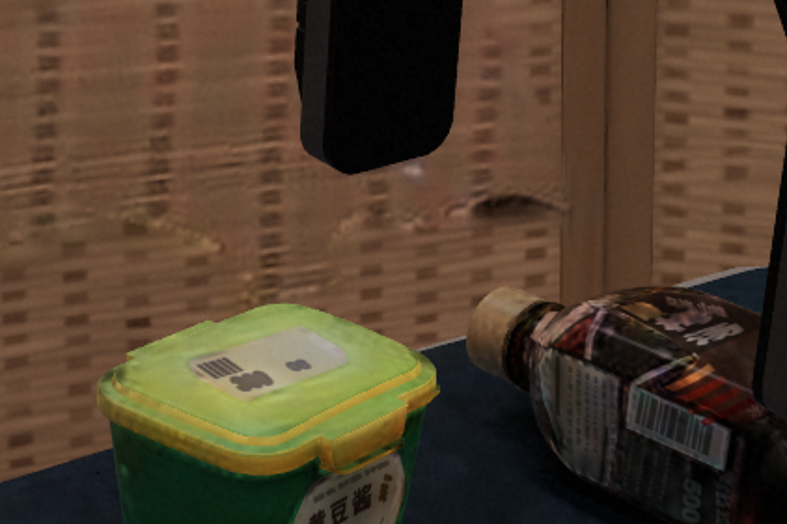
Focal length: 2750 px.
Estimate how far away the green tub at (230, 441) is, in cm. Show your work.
True size ≈ 9.3 cm
Edges: (119, 498), (419, 438)
Size in the image = √((419 − 119)² + (498 − 438)²) = 306 px
Distance = focal length × true size ÷ size in the image = 2750 × 9.3 ÷ 306 = 83.6 cm
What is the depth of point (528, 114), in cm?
157.3
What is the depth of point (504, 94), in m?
1.562
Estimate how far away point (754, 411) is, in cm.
85.2
